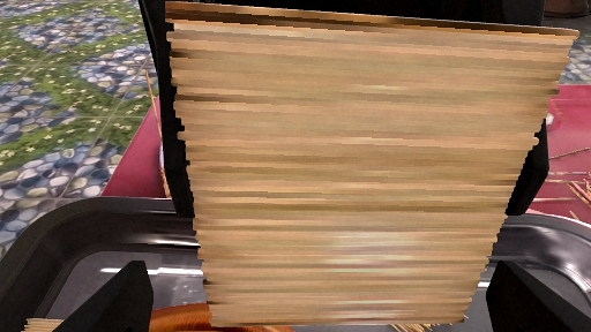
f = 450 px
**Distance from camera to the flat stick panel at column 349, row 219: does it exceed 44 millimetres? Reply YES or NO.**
YES

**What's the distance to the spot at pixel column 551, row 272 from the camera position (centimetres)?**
approximately 23.6 centimetres

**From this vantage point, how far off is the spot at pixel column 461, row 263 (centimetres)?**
approximately 10.5 centimetres

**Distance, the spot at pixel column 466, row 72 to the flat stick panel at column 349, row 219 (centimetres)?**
approximately 3.8 centimetres

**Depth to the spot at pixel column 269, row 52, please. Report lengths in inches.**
approximately 2.8 inches

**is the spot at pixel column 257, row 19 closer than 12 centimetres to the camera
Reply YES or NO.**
YES

